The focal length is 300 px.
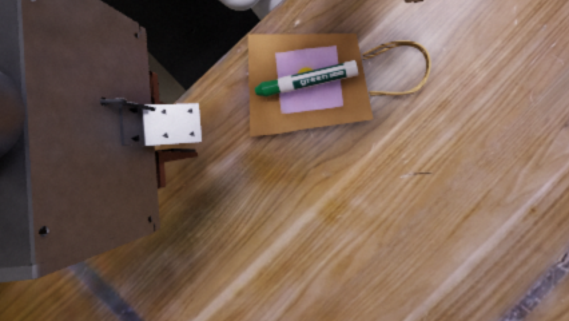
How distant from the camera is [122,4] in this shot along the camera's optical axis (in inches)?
39.16

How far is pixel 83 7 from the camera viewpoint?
188 millimetres

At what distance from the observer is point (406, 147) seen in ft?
1.132

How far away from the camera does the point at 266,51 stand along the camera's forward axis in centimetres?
37.6

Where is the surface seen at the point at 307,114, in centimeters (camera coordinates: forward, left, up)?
(36.7, -3.8, 5.8)

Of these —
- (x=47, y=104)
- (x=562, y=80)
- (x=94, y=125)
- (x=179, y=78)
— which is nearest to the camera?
(x=47, y=104)

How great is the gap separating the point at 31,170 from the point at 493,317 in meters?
0.436

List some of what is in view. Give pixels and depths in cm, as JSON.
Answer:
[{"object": "light purple paper note", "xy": [327, 98], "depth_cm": 35.9}, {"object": "brown paper bag", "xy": [261, 67], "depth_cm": 37.7}]

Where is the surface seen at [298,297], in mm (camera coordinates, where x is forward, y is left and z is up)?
(382, -29, -164)

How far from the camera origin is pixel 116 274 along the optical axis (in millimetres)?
438

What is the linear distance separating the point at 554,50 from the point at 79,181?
1.540ft

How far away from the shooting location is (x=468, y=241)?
330 mm

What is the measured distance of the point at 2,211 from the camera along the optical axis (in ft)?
0.525

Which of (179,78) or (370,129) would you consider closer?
(370,129)

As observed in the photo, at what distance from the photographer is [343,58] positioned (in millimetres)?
357

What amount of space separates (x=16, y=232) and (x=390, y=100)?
0.327 metres

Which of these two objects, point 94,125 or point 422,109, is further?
point 422,109

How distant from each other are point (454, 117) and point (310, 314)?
0.979 ft
